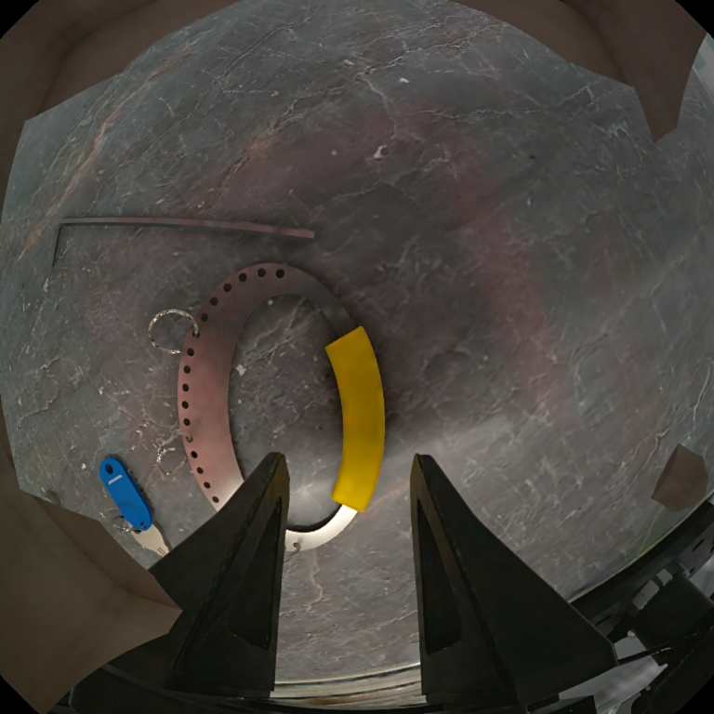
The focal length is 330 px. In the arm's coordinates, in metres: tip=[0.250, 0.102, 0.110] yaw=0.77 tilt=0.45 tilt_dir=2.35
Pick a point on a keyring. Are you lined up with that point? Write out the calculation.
Keyring: pixel (360, 444)
Spot straight below the gripper: (351, 437)
Offset right in the picture ≈ 0.004 m
Offset up in the picture ≈ -0.003 m
Picture right, in the arm's axes = (cos(yaw), sin(yaw)) = (cos(0.77), sin(0.77)) = (0.718, 0.696)
Picture up, in the arm's axes = (-sin(yaw), cos(yaw)) = (-0.696, 0.718)
Move = offset right · picture right + offset up · picture up = 0.004 · (0.718, 0.696) + (-0.003) · (-0.696, 0.718) = (0.005, 0.001) m
Goal = tip + move = (0.250, 0.102) + (0.005, 0.001) = (0.255, 0.103) m
Distance to move = √(0.005² + 0.001²) = 0.005 m
Lined up (within 0.02 m)? 0.005 < 0.02, so yes
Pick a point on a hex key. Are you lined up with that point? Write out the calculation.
Hex key: pixel (184, 224)
Spot straight below the gripper: (351, 437)
Offset right in the picture ≈ -0.074 m
Offset up in the picture ≈ 0.093 m
Picture right, in the arm's axes = (cos(yaw), sin(yaw)) = (cos(0.77), sin(0.77)) = (0.718, 0.696)
Picture up, in the arm's axes = (-sin(yaw), cos(yaw)) = (-0.696, 0.718)
Move = offset right · picture right + offset up · picture up = -0.074 · (0.718, 0.696) + 0.093 · (-0.696, 0.718) = (-0.118, 0.015) m
Goal = tip + move = (0.250, 0.102) + (-0.118, 0.015) = (0.132, 0.117) m
Distance to move = √((-0.118)² + 0.015²) = 0.119 m
Lined up (within 0.02 m)? 0.119 ≥ 0.02, so no
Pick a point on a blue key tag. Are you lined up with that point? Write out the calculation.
Blue key tag: pixel (125, 483)
Spot straight below the gripper: (351, 437)
Offset right in the picture ≈ -0.127 m
Offset up in the picture ≈ -0.037 m
Picture right, in the arm's axes = (cos(yaw), sin(yaw)) = (cos(0.77), sin(0.77)) = (0.718, 0.696)
Picture up, in the arm's axes = (-sin(yaw), cos(yaw)) = (-0.696, 0.718)
Move = offset right · picture right + offset up · picture up = -0.127 · (0.718, 0.696) + (-0.037) · (-0.696, 0.718) = (-0.065, -0.115) m
Goal = tip + move = (0.250, 0.102) + (-0.065, -0.115) = (0.185, -0.013) m
Distance to move = √((-0.065)² + (-0.115)²) = 0.132 m
Lined up (within 0.02 m)? 0.132 ≥ 0.02, so no
